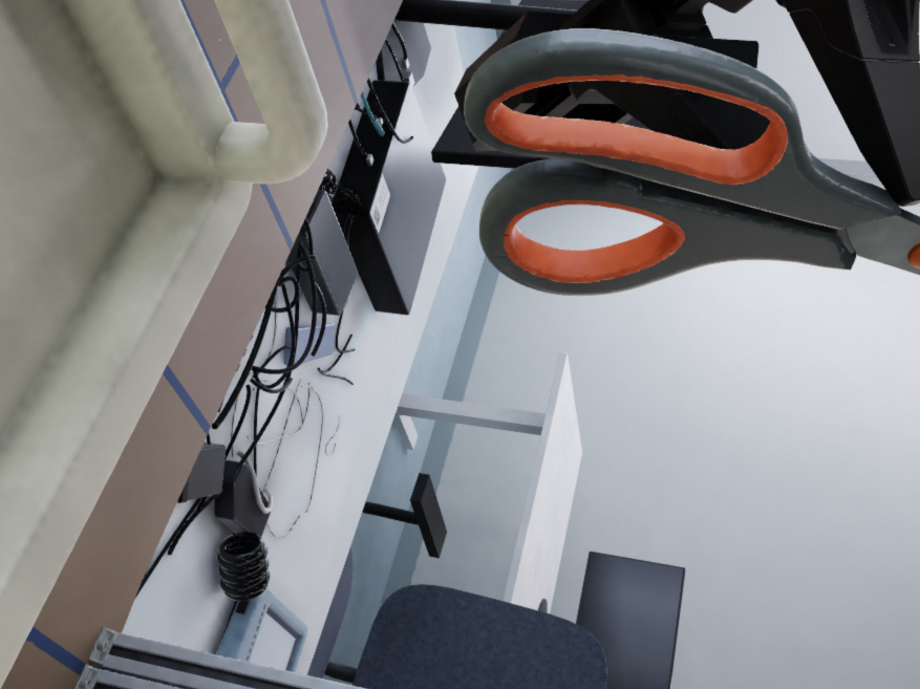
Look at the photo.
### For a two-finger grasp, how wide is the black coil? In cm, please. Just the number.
5.9

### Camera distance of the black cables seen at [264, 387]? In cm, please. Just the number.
110.9

